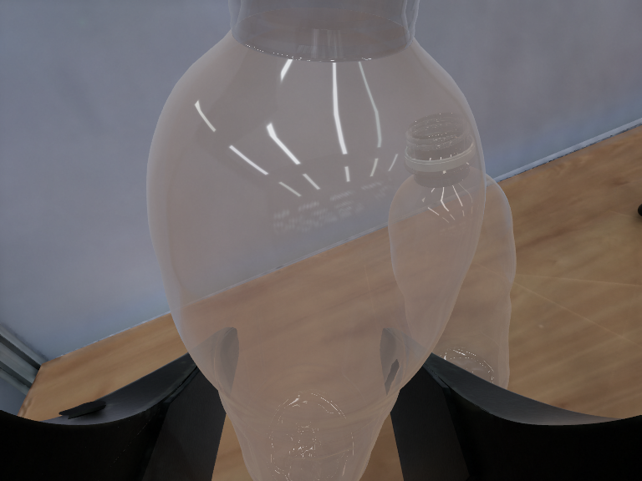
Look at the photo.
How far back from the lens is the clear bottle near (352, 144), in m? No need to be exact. approximately 0.04 meters
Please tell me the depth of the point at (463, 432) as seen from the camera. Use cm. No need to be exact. approximately 7 centimeters
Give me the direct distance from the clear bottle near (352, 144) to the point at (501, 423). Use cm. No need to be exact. approximately 6 centimeters
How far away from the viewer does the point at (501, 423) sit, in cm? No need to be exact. approximately 6 centimeters
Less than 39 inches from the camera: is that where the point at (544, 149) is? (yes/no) yes
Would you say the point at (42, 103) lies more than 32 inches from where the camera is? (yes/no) no
